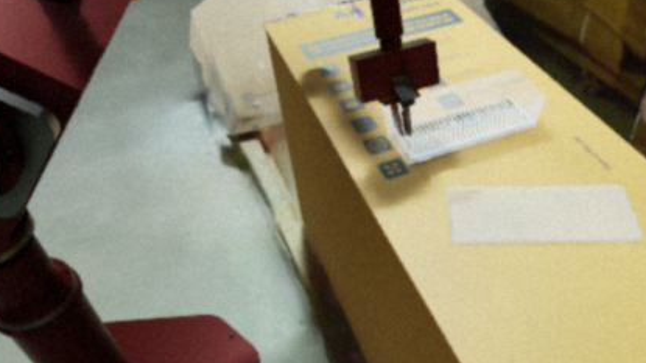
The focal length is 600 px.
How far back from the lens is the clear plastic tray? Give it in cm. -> About 105.5 centimetres
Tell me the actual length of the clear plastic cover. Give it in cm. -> About 28.9 centimetres
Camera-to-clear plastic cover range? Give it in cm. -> About 94.6 centimetres
